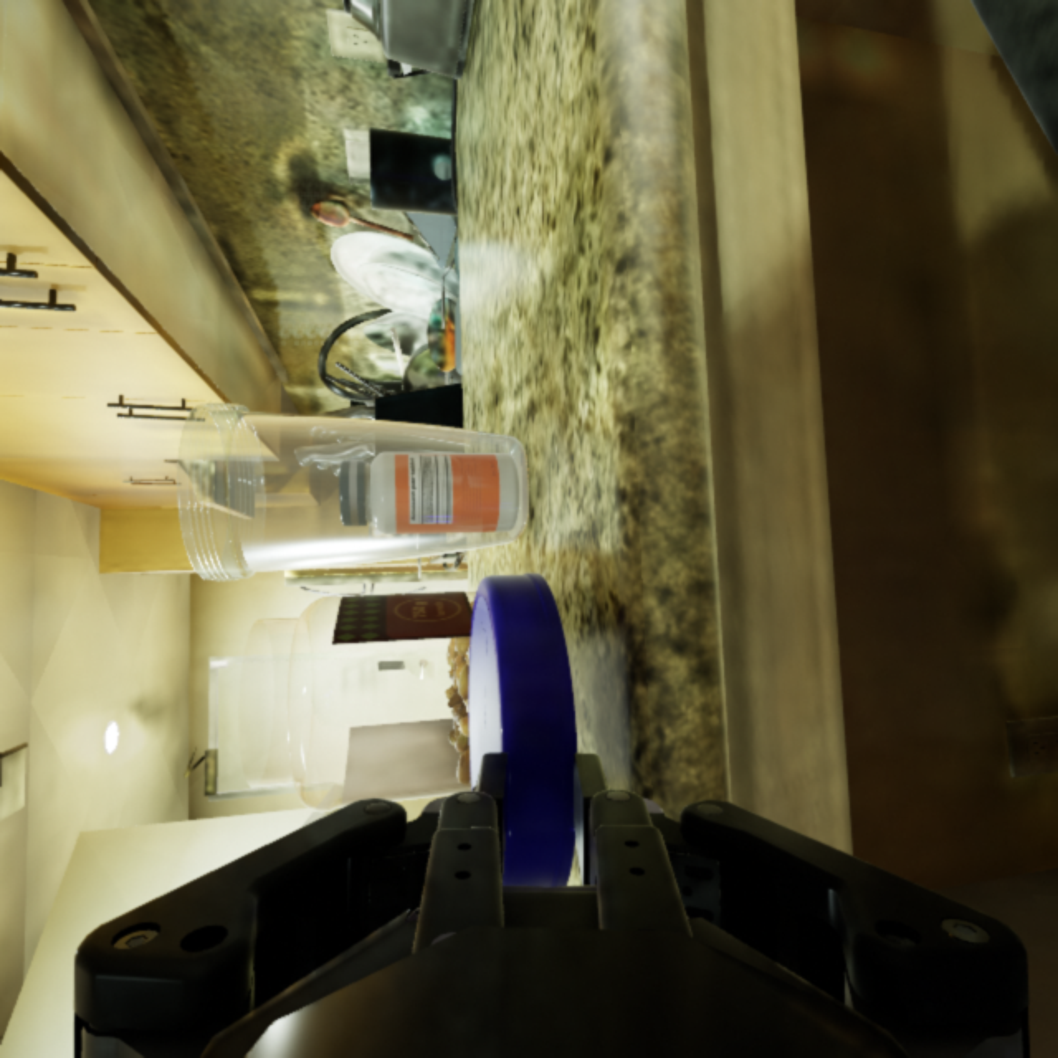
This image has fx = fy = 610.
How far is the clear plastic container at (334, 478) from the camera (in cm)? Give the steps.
True size ≈ 18.4 cm
Opposite edges: (177, 491), (528, 491)
Size in the image = 528 - 177 = 351 px
Distance = focal length × true size / size in the image = 610 × 18.4 / 351 = 32.0 cm
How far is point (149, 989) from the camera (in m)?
0.08
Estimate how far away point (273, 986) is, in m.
0.10
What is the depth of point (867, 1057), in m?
0.05
